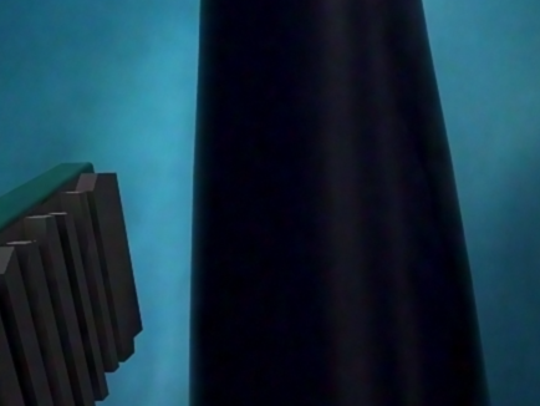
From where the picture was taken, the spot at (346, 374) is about 6.0 centimeters away.
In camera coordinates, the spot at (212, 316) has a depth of 7.0 centimeters.
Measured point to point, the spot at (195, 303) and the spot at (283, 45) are 3.4 centimeters apart.
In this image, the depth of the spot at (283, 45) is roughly 7.7 centimeters.
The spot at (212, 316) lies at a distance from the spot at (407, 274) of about 2.3 centimeters.
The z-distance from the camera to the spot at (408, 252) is 6.7 centimeters.
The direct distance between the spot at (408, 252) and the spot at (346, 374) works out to 1.6 centimeters.
